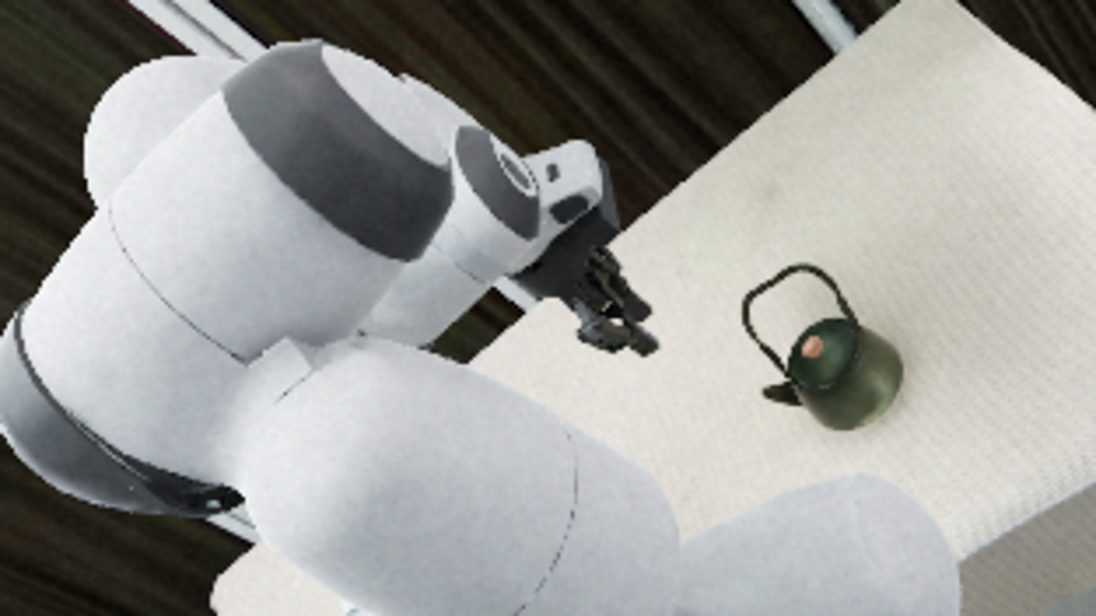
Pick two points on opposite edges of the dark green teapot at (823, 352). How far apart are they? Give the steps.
Real size ~ 6.4 cm
Edge pixels: (798, 378), (850, 326)
Size in pixels = sqrt((850 - 798)**2 + (378 - 326)**2) = 74 px
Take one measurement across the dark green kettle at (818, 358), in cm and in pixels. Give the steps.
Real size ~ 16.0 cm
Edge pixels: (753, 287), (875, 422)
Size in pixels = sqrt((875 - 753)**2 + (422 - 287)**2) = 182 px
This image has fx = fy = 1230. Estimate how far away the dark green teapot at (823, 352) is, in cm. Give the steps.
Depth = focal length * real size / size in pixels = 1230 * 6.4 / 74 = 106.4 cm
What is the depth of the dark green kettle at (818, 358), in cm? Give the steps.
Depth = focal length * real size / size in pixels = 1230 * 16.0 / 182 = 108.1 cm
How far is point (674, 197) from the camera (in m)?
1.454
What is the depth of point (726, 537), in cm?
62.2
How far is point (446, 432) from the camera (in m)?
0.458
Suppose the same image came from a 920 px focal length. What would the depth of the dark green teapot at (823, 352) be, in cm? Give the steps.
Depth = focal length * real size / size in pixels = 920 * 6.4 / 74 = 79.6 cm
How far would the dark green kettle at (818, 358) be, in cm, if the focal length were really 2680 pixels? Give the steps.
Depth = focal length * real size / size in pixels = 2680 * 16.0 / 182 = 235.6 cm
